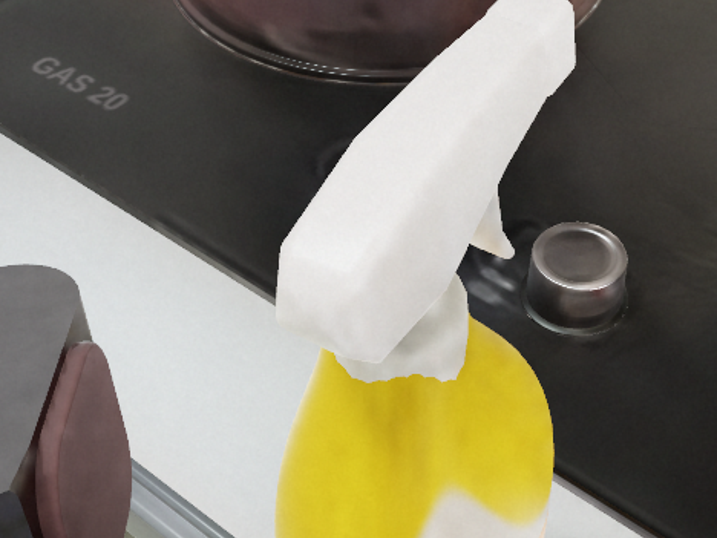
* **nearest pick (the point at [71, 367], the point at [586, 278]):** The point at [71, 367]
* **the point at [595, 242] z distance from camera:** 47 cm
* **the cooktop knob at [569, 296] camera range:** 45 cm
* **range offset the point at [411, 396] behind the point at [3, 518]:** 11 cm
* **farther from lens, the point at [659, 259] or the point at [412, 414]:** The point at [659, 259]
